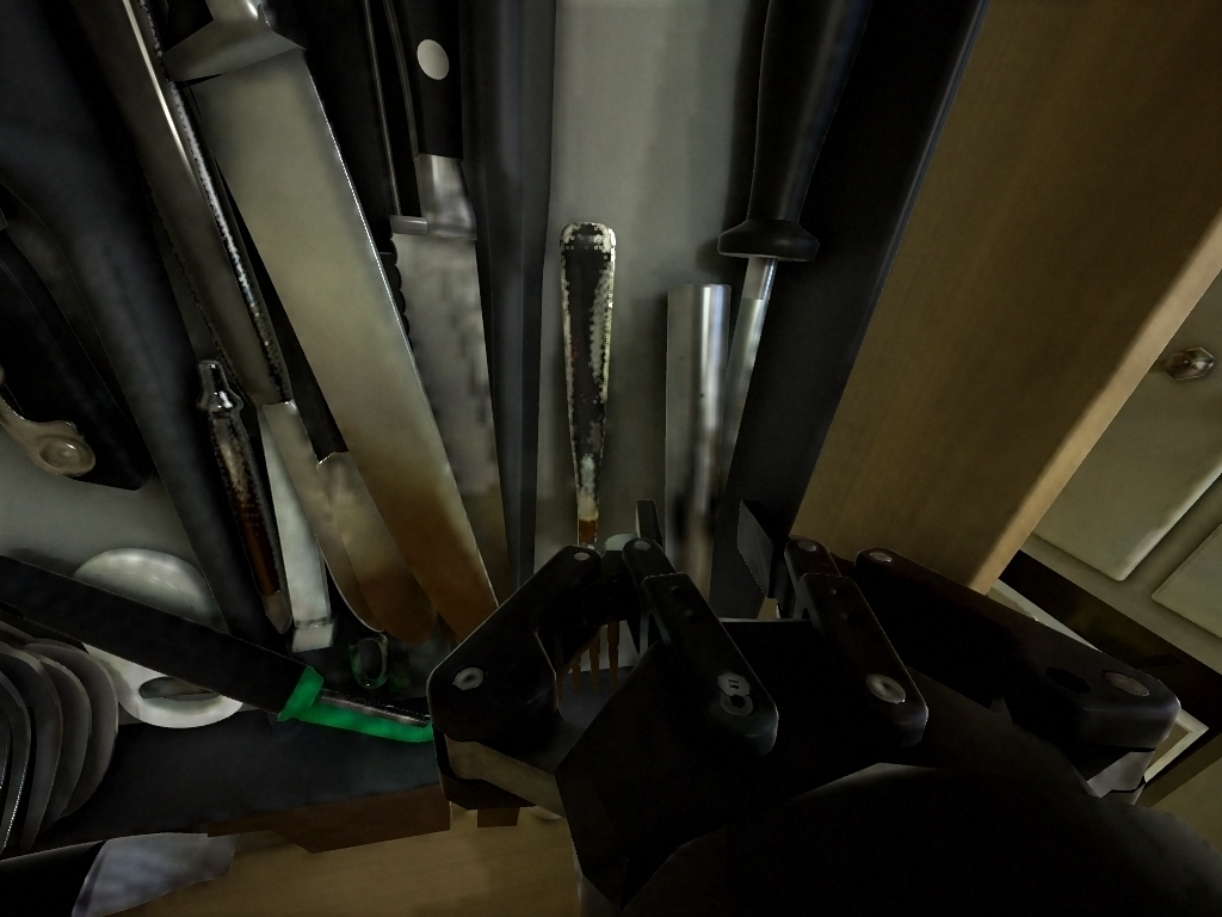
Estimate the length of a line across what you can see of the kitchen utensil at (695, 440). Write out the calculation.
Physical span ~ 2.1 cm
Opposite edges: (665, 439), (721, 442)
Apparent span = sqrt((721 - 665)**2 + (442 - 439)**2) = 56 px
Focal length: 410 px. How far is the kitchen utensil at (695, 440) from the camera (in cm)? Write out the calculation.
Distance = focal length * physical span / apparent span = 410 * 2.1 / 56 = 15.4 cm
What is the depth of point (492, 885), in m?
0.268
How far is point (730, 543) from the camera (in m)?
0.194
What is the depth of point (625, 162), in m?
0.132
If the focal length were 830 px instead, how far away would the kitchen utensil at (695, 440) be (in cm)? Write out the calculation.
Distance = focal length * physical span / apparent span = 830 * 2.1 / 56 = 31.1 cm
